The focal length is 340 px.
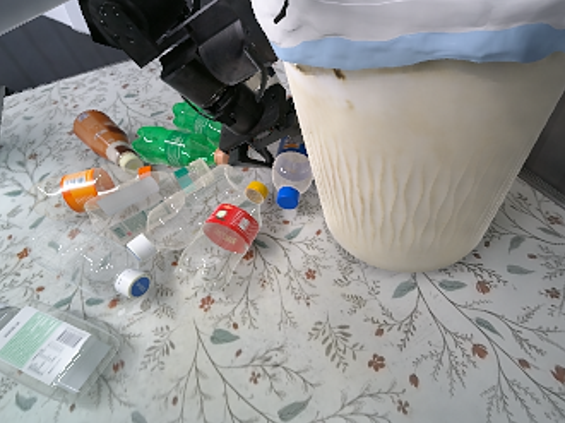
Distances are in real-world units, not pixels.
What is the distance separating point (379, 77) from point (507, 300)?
29.8 centimetres

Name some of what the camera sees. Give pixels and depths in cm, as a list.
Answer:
- clear plastic bottle (201, 261): 39.9 cm
- brown plastic bottle (103, 142): 60.8 cm

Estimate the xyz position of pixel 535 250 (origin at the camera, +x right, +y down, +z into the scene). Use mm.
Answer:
(311, 48, 374)

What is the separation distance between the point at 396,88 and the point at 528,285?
301mm

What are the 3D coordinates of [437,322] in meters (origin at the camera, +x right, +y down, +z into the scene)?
(0.171, 0.121, 0.350)

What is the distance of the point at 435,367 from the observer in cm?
32.3

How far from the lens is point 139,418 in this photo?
0.36 meters

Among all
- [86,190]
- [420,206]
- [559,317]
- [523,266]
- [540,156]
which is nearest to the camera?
[420,206]

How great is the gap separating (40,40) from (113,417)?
88.6cm

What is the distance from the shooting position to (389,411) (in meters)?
0.31

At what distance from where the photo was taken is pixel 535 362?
0.30 m

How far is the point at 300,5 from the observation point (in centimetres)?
20.4

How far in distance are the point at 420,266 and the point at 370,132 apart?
202mm

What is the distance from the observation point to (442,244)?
33.8 cm

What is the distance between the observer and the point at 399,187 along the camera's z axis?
0.28 m

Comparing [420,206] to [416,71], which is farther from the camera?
[420,206]

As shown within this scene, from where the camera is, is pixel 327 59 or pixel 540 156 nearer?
pixel 327 59

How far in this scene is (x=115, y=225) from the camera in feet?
1.59
